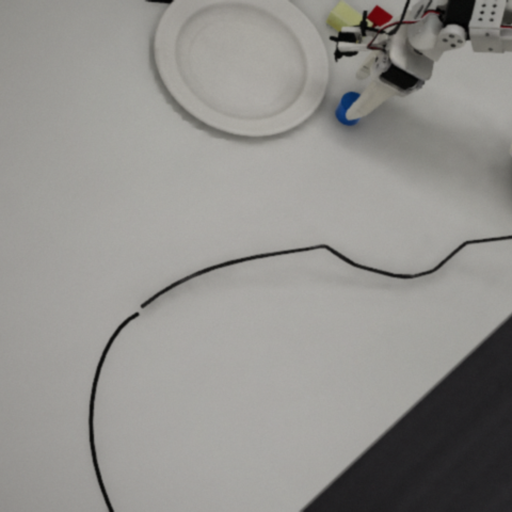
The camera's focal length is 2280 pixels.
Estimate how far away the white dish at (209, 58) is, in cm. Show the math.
Real size ~ 17.0 cm
Opposite edges: (157, 68), (329, 68)
Size in pixels = 329 - 157 = 172 px
Depth = focal length * real size / size in pixels = 2280 * 17.0 / 172 = 225.3 cm
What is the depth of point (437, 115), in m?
2.238
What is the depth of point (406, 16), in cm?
211.8
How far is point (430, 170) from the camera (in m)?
2.206
